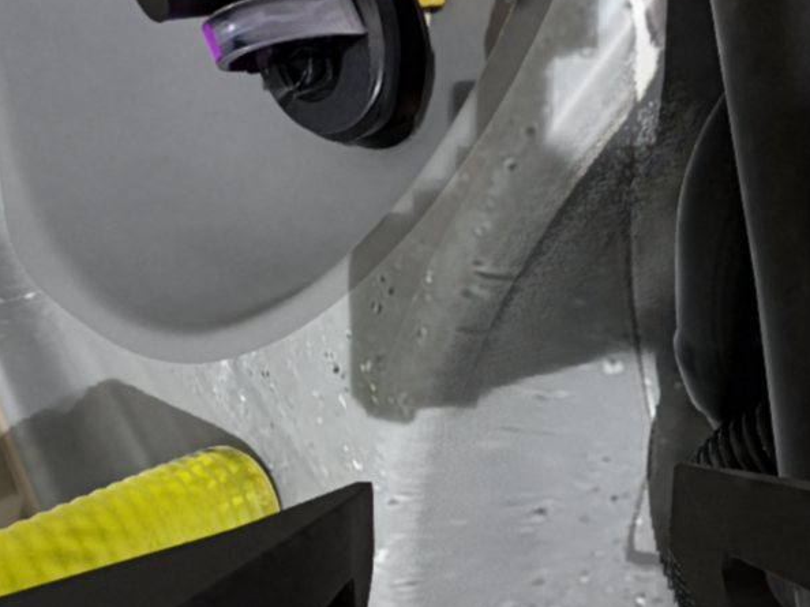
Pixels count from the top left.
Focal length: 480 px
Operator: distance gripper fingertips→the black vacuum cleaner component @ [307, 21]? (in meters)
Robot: 0.318 meters
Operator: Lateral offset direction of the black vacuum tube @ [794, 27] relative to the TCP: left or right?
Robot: right
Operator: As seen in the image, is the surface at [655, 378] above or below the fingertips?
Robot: above
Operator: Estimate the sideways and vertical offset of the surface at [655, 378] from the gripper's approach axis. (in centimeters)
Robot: right 9.7 centimeters and down 3.4 centimeters
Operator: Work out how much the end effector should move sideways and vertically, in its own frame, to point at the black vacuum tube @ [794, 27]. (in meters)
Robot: right 0.054 meters and up 0.083 meters
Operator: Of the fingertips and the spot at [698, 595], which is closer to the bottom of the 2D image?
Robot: the spot at [698, 595]
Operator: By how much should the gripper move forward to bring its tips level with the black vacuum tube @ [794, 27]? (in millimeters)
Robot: 24 millimeters
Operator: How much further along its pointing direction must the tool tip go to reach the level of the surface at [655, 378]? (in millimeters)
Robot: 178 millimeters
